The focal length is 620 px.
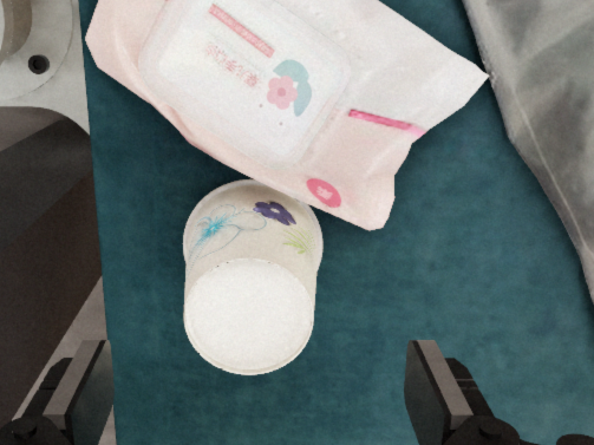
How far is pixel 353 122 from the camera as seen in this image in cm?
26.8

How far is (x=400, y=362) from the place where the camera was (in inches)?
13.91

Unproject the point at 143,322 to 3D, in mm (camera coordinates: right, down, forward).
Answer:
(-85, 55, 338)

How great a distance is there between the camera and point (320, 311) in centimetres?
34.1

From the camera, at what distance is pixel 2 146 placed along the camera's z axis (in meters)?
1.02

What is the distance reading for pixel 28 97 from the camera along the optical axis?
2.624 feet

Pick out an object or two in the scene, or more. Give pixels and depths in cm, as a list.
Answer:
- white paper cup (226, 233): 26.5 cm

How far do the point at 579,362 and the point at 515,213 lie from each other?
10.0 cm

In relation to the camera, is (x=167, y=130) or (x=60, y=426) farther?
(x=167, y=130)

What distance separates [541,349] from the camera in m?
0.35

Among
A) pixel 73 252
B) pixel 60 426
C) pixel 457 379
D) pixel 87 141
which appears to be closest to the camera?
pixel 60 426

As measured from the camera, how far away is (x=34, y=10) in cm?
75.6

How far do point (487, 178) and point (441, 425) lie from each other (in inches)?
7.73

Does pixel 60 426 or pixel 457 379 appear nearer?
pixel 60 426

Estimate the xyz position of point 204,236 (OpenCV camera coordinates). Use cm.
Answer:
(-4.1, 0.6, 27.6)

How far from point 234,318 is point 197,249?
3.7cm

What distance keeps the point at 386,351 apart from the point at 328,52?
179 millimetres

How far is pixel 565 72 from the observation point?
0.864 ft
